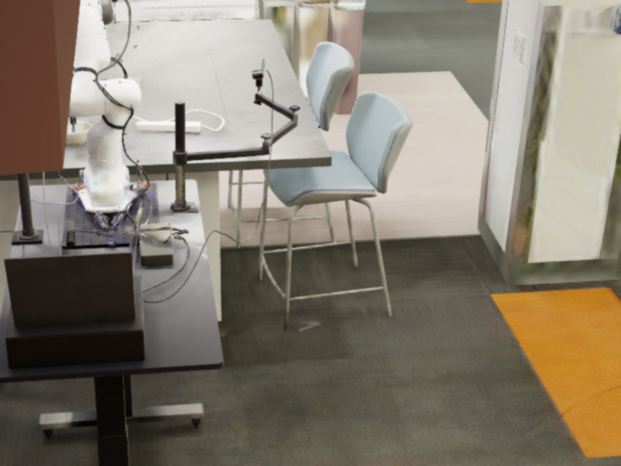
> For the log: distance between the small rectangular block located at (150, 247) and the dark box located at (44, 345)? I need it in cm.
~64 cm
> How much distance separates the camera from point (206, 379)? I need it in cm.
The depth is 481 cm.
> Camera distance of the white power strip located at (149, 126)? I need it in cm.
It's about 459 cm away.
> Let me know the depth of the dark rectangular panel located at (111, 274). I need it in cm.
About 297 cm from the camera.
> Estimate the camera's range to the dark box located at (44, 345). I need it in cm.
The dark box located at (44, 345) sits about 303 cm away.
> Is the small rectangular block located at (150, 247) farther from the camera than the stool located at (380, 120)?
no
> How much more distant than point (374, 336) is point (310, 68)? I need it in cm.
82 cm farther.
